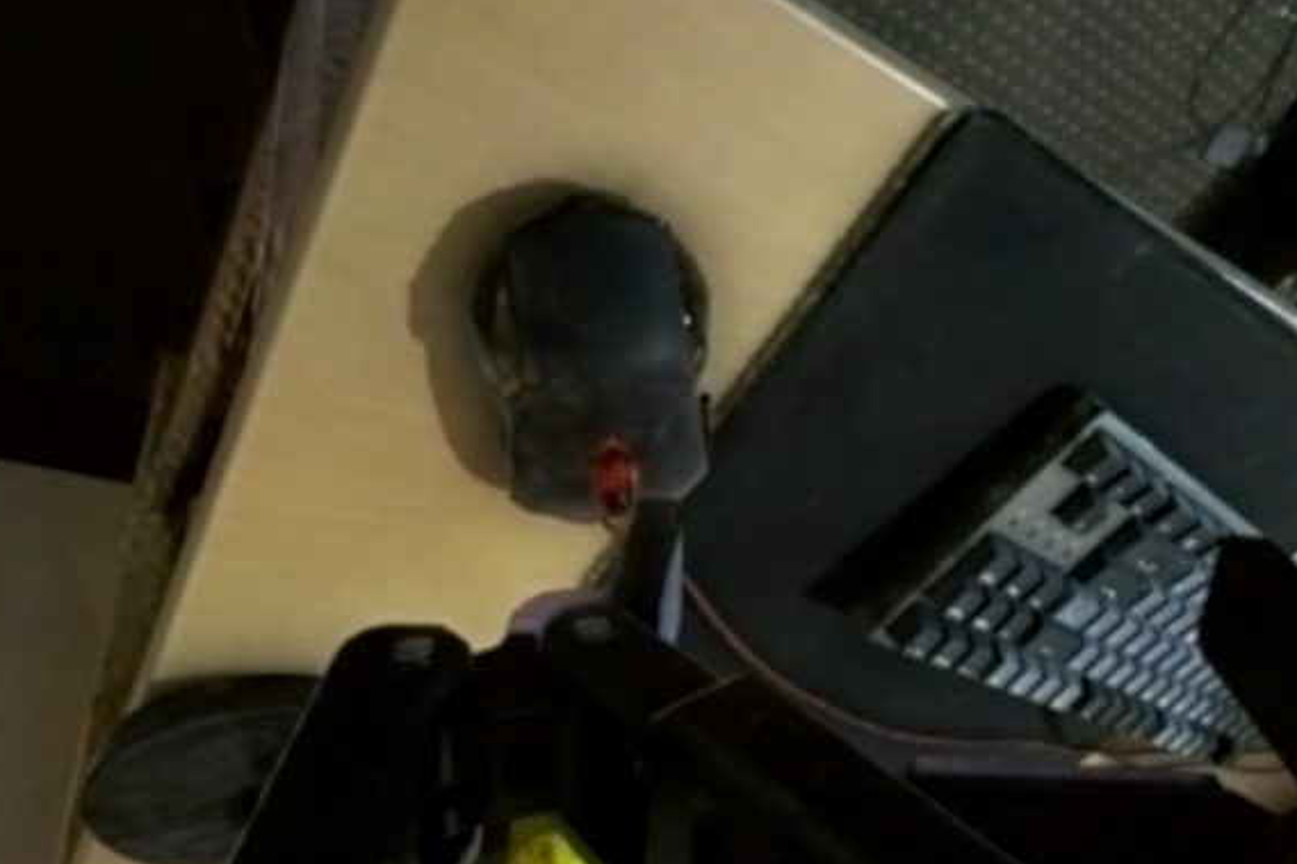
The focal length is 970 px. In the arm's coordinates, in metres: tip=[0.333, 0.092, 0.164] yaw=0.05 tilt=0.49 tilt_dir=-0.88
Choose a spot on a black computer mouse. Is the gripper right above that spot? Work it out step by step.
Black computer mouse: at (623, 386)
Where the gripper would land: (722, 145)
Offset right in the image ≈ -0.037 m
Offset up in the image ≈ -0.047 m
Image right, in the arm's axes = (cos(yaw), sin(yaw)) = (cos(0.05), sin(0.05)) = (0.999, 0.050)
Image up, in the arm's axes = (-sin(yaw), cos(yaw)) = (-0.050, 0.999)
Move = offset right × image right + offset up × image up = -0.037 × (0.999, 0.050) + (-0.047) × (-0.050, 0.999) = (-0.035, -0.049) m
Goal = tip + move = (0.333, 0.092) + (-0.035, -0.049) = (0.298, 0.043) m
Distance to move = √((-0.035)² + (-0.049)²) = 0.060 m
Lined up (within 0.02 m)? 0.060 ≥ 0.02, so no
